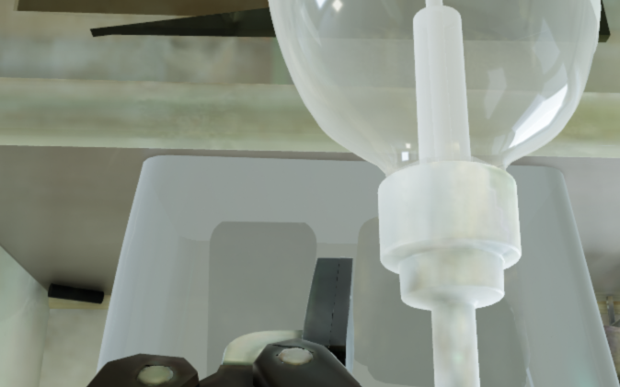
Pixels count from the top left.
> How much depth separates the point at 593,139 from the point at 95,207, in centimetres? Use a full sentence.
The difference in camera distance, the point at 95,207 minus the point at 593,139, is 18.4 cm.
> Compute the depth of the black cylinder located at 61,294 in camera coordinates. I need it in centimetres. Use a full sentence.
The black cylinder located at 61,294 sits 108.0 cm from the camera.
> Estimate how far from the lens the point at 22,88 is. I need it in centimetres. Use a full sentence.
The point at 22,88 sits 66.4 cm from the camera.
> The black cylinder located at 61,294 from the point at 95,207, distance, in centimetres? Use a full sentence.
In the real scene, the black cylinder located at 61,294 and the point at 95,207 are separated by 28.3 cm, point to point.
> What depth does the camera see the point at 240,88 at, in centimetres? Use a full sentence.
The depth of the point at 240,88 is 66.5 cm.
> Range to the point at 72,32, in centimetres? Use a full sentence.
From the viewpoint of this photo, the point at 72,32 is 72.1 cm away.
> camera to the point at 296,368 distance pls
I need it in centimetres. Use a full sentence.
From the look of it, the point at 296,368 is 12.1 cm from the camera.
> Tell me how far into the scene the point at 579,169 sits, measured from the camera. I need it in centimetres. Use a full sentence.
From where the picture was taken, the point at 579,169 is about 73.2 cm away.
